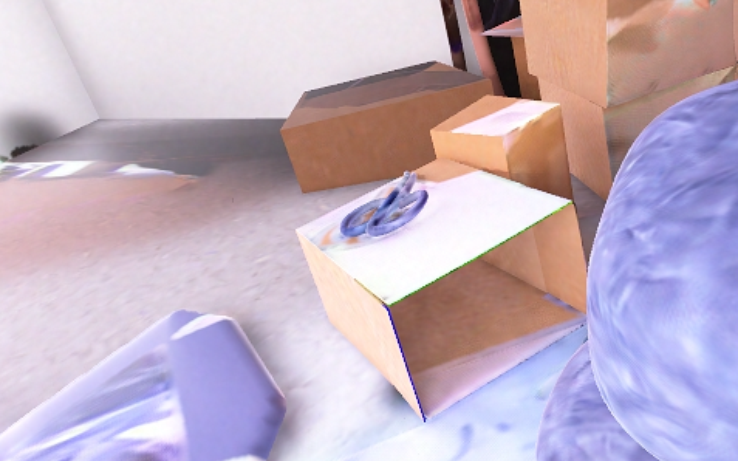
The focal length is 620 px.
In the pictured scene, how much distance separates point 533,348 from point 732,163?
54.8 centimetres

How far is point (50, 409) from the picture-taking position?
1.021 m

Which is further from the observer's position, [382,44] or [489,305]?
[382,44]

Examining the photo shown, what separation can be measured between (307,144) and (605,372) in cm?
132.5

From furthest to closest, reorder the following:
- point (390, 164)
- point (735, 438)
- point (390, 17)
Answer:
point (390, 17) → point (390, 164) → point (735, 438)

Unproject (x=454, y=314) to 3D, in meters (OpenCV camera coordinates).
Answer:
(0.141, 0.141, 1.044)

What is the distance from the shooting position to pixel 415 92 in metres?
1.567

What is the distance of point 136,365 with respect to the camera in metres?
1.057

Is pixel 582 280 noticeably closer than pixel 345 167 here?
Yes

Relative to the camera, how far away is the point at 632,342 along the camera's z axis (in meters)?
0.376

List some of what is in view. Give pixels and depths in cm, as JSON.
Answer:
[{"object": "cardboard box", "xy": [503, 279], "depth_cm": 109.8}]

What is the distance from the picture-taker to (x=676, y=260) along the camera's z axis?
369 mm

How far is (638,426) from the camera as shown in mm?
408

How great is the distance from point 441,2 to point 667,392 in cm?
149.8

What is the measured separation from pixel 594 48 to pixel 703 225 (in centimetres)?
79.6

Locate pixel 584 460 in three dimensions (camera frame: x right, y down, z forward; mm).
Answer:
(181, 195, 535)

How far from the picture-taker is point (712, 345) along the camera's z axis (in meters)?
0.337

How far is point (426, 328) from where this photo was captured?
1.031 meters
